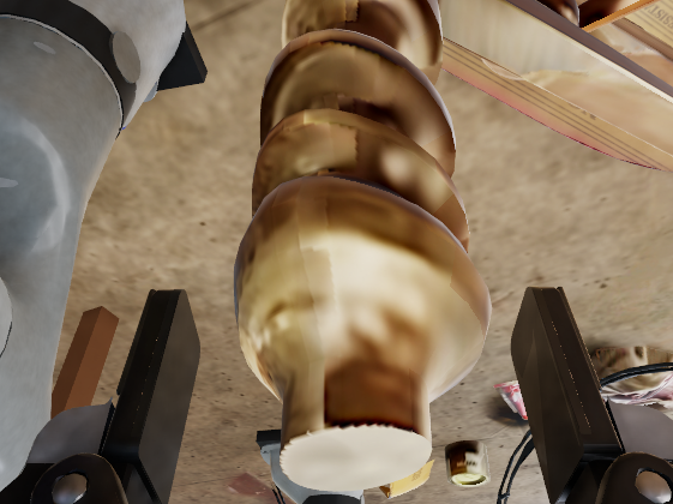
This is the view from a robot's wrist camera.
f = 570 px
From the camera, how far is pixel [2, 315] in centimetres? A rough figure will do.
Estimated at 26 cm.

What distance separates the small lidded tin near [460, 455] from the camera in centimetres? A rough figure will do.
I'd say 113 cm.

Along the camera's viewing axis, how much farther is pixel [92, 46] than pixel [164, 371] in centimetres? A rough figure will do.
Depth difference is 26 cm.

At what distance from the camera does pixel [563, 37] appear in centimetres? A rough figure will do.
Approximately 21 cm.

Quick one: depth of pixel [161, 305] in centimetres? A rough figure will do.
Close to 11 cm.

At what distance from the camera does pixel [108, 466] appear in centimetres? A rough figure will do.
Its depth is about 8 cm.

